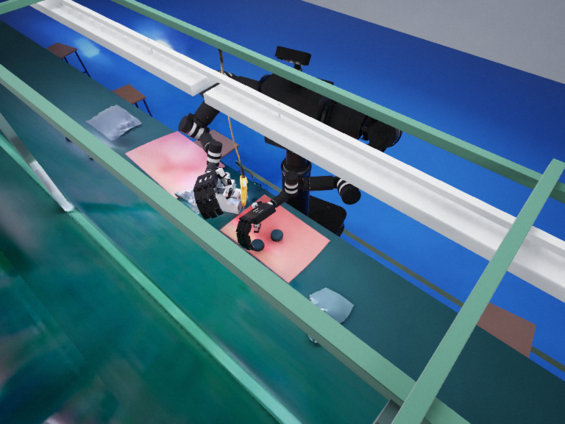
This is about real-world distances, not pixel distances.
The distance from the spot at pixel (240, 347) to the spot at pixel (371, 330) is 0.6 m.
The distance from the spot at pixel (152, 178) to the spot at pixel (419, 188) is 1.9 m.
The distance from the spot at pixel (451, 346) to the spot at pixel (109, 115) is 2.8 m.
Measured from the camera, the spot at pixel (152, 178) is 2.4 m away.
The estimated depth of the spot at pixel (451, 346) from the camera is 0.6 m.
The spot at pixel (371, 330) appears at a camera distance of 1.7 m.
